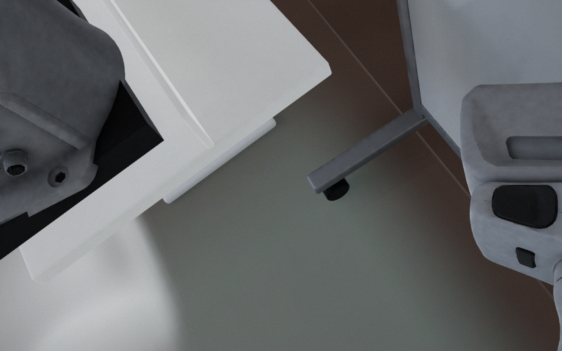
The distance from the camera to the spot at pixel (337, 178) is 119.5 cm.
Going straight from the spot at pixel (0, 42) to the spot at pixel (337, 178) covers 89.7 cm.
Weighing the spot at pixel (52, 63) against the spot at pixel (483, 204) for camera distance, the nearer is the spot at pixel (483, 204).
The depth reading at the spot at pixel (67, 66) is 39.1 cm.
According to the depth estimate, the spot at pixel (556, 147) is 32.8 cm from the camera.
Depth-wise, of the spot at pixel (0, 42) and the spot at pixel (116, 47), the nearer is the spot at pixel (0, 42).
